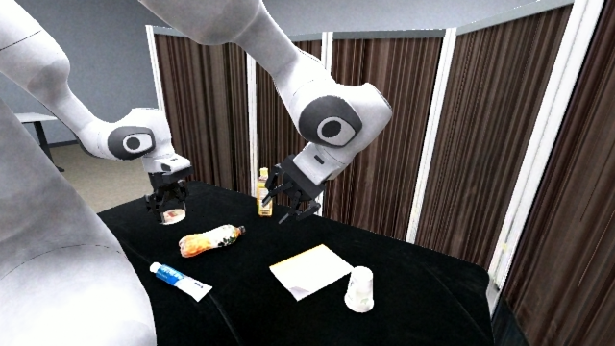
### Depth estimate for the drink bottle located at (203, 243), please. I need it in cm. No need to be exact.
82 centimetres.

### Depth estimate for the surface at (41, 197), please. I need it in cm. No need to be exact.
20 centimetres.

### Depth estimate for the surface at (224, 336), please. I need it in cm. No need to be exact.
57 centimetres.

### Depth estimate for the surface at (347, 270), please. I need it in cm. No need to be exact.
78 centimetres.

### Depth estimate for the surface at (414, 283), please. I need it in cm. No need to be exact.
75 centimetres.

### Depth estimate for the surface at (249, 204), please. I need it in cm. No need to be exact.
119 centimetres.

